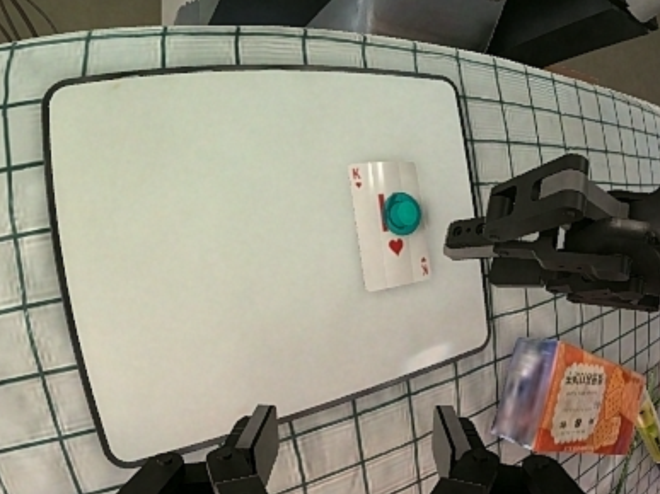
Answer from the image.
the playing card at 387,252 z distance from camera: 30.4 centimeters
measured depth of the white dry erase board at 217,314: 25.5 centimeters
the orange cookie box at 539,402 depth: 32.8 centimeters
